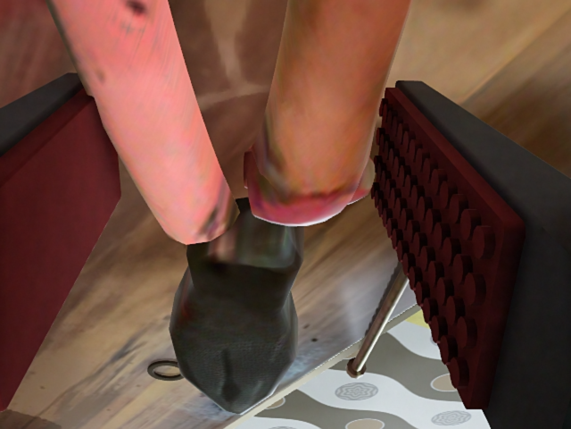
The distance of point (69, 147) from the long brass bolt located at (371, 339) is about 183 mm.
Between the long brass bolt located at (371, 339) and point (449, 225), the one that comes first in depth is point (449, 225).
Comparing the small washer ring located at (166, 378) with point (452, 239), the object at greater depth is the small washer ring located at (166, 378).
The camera sees point (295, 88) at a depth of 88 mm.
Point (128, 121) has a depth from the camera of 92 mm.
Point (69, 147) is at a depth of 79 mm.
